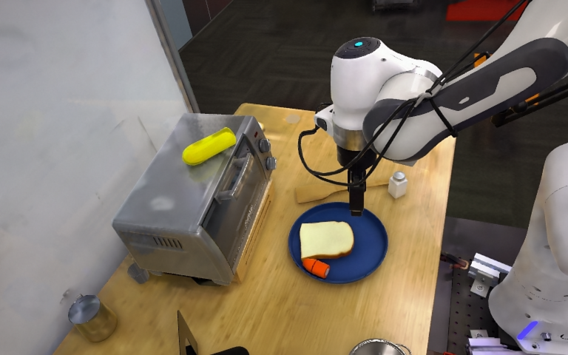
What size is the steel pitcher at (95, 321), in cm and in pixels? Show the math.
Real size ≈ 10.9 cm
Opposite edges: (75, 301), (110, 335)
Apparent size = sqrt((110 - 75)^2 + (335 - 301)^2) = 49 px
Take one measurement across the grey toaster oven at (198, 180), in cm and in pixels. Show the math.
Real size ≈ 42.2 cm
Opposite edges: (161, 275), (224, 114)
Apparent size = sqrt((224 - 161)^2 + (275 - 114)^2) = 173 px
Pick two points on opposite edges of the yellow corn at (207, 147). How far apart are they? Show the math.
Real size ≈ 13.1 cm
Opposite edges: (182, 160), (234, 134)
Apparent size = sqrt((234 - 182)^2 + (160 - 134)^2) = 58 px
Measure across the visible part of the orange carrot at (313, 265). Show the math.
Real size ≈ 6.4 cm
Opposite edges: (303, 261), (328, 272)
Apparent size = sqrt((328 - 303)^2 + (272 - 261)^2) = 27 px
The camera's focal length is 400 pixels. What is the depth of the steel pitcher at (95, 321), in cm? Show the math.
Depth = focal length * real size / apparent size = 400 * 10.9 / 49 = 89.0 cm
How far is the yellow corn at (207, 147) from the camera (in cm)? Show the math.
Depth = focal length * real size / apparent size = 400 * 13.1 / 58 = 90.3 cm
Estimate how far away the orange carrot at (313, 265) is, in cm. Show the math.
Depth = focal length * real size / apparent size = 400 * 6.4 / 27 = 94.8 cm
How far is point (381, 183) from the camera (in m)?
1.122
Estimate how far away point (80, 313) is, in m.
0.903
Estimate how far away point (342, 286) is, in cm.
92.1
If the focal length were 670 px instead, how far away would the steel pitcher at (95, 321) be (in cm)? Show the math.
Depth = focal length * real size / apparent size = 670 * 10.9 / 49 = 149.0 cm
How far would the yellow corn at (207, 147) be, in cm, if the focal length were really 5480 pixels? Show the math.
Depth = focal length * real size / apparent size = 5480 * 13.1 / 58 = 1237.7 cm
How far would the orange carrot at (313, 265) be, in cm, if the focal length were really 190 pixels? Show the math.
Depth = focal length * real size / apparent size = 190 * 6.4 / 27 = 45.0 cm
